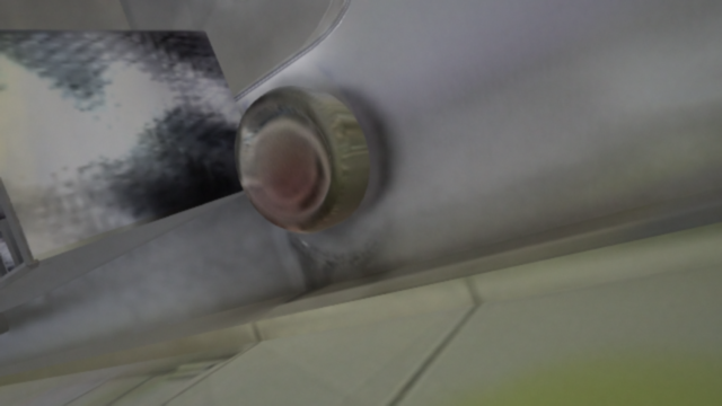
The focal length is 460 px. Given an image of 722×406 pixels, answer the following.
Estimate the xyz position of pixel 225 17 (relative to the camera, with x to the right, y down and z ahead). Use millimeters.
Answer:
(-138, -188, 470)

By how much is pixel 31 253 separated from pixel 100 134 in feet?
0.161

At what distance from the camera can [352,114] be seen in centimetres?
18.4

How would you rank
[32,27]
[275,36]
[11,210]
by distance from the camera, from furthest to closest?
[32,27]
[275,36]
[11,210]

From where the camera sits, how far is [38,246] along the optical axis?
14.7cm

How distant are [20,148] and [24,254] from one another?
0.115 ft

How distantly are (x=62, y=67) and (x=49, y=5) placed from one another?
1.408ft

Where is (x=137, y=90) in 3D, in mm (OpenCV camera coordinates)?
(-91, -45, 188)

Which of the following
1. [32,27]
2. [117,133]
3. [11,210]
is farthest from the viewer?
[32,27]

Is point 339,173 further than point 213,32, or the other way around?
point 213,32

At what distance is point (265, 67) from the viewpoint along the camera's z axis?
0.452 meters

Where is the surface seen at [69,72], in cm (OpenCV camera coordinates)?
(-10.7, -4.8, 17.1)

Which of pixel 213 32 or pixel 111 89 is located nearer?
pixel 111 89

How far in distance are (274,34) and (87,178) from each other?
31.4 cm

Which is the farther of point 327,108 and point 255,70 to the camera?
point 255,70

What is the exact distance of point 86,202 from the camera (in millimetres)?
161

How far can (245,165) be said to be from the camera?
0.201 meters

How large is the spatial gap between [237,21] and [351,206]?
352mm

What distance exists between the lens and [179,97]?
20.1 cm

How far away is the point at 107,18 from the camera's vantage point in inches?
21.18

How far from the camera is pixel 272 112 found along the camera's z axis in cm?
18.8

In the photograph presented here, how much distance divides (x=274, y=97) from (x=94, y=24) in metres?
0.466

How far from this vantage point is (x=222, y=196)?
20.3 cm
